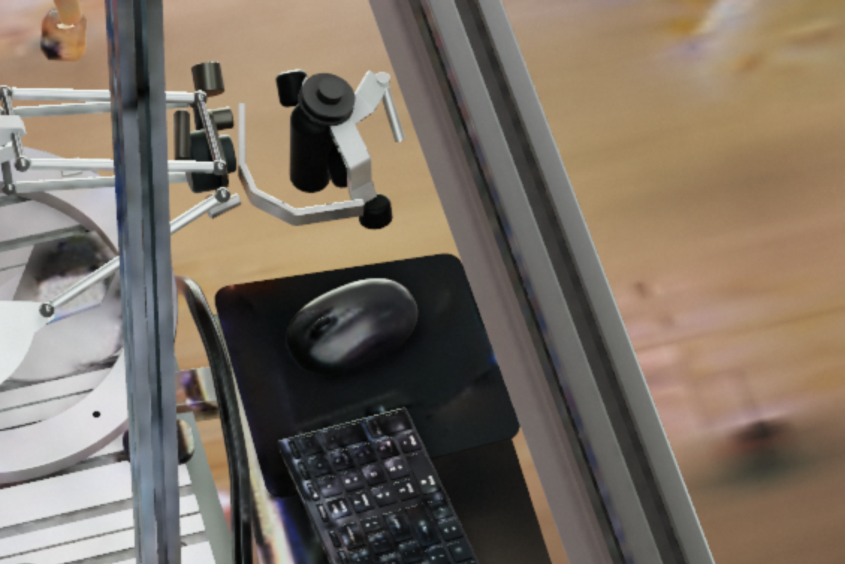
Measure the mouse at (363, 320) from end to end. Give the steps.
Actual size ≈ 10.3 cm
Edge pixels: (288, 353), (414, 299)
Size in the image = √((414 − 288)² + (353 − 299)²) = 137 px
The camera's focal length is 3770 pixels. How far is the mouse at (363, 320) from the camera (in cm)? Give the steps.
Distance = focal length × actual size / size in the image = 3770 × 10.3 / 137 = 283.4 cm
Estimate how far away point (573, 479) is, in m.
1.681
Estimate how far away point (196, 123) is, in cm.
275.8
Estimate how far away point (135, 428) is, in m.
2.420
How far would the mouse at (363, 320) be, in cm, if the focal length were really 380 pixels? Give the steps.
Distance = focal length × actual size / size in the image = 380 × 10.3 / 137 = 28.6 cm
